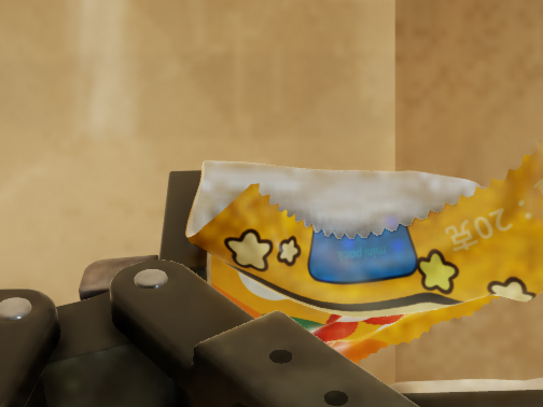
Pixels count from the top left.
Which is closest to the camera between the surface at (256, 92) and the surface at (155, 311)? surface at (155, 311)
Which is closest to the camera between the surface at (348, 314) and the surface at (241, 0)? surface at (348, 314)
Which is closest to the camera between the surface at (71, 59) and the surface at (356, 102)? surface at (71, 59)
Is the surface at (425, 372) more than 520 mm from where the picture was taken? No.
